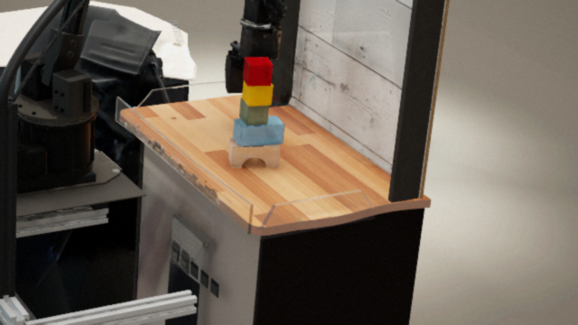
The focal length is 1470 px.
* **camera-to-wooden arch block @ (272, 152) distance:** 1.90 metres
* **closer: the green block @ (247, 118) or the point at (153, 67):** The green block @ (247, 118)
* **the red block @ (254, 74) depth value:** 1.85 metres
* **spatial distance the wooden arch block @ (272, 152) to the yellow block @ (256, 96):** 0.08 metres
* **distance the blue block @ (260, 132) to the red block @ (254, 74):** 0.08 metres
* **the point at (366, 246) depth (from camera):** 1.85 metres
* **straight-line distance the point at (365, 225) to the green block @ (247, 118):** 0.20 metres
* **camera proximity the blue block @ (260, 132) vs the point at (85, 301):** The blue block @ (260, 132)
